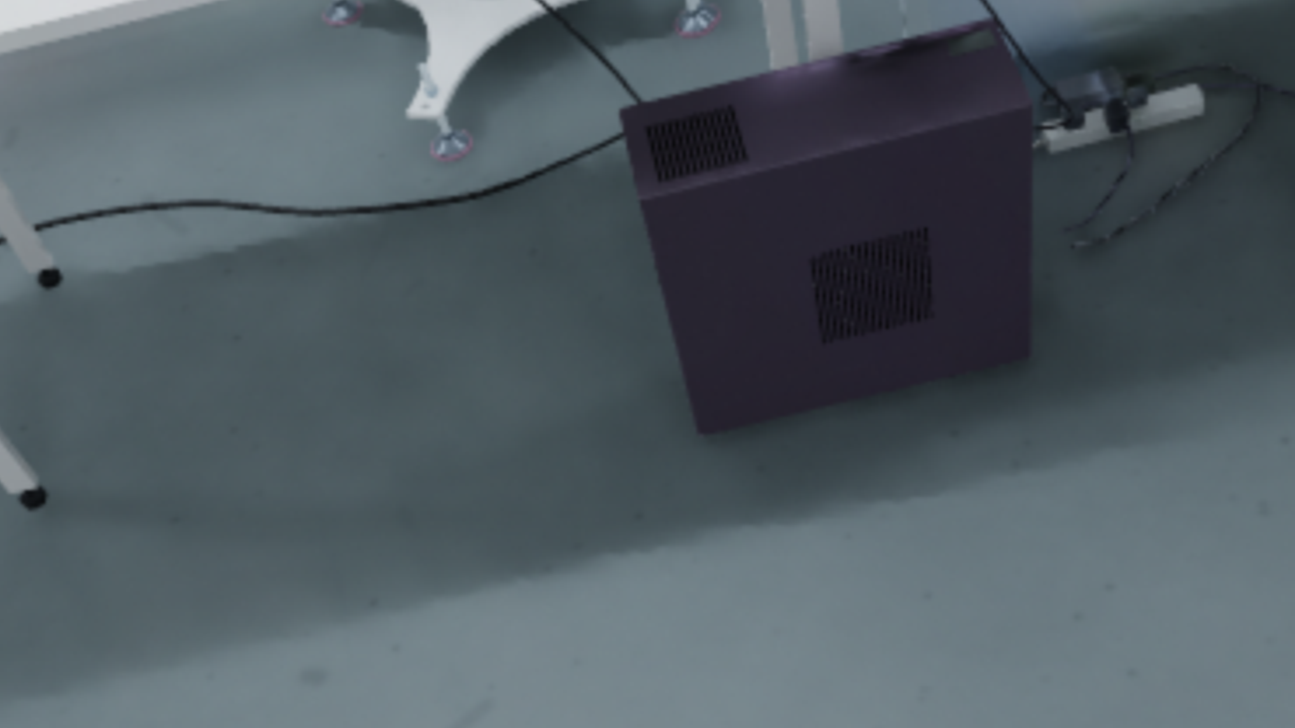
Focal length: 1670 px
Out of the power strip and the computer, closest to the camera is the computer.
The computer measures 0.5 meters across.
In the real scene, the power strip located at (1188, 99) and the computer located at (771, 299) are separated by 0.9 meters, point to point.
